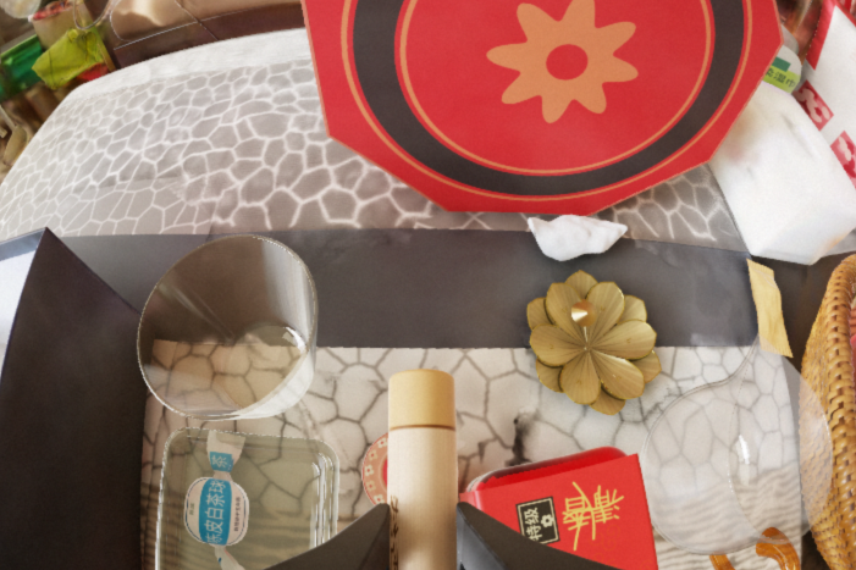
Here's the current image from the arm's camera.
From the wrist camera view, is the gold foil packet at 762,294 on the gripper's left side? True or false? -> false
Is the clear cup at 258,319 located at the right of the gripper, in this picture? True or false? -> false
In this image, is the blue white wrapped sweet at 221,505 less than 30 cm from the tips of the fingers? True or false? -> true
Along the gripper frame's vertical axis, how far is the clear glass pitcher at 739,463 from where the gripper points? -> down 2.4 in
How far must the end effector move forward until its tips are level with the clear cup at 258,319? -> 6.3 in
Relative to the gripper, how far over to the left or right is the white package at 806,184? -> right 11.5 in
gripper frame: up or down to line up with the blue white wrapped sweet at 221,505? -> down
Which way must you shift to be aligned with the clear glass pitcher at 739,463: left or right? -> right
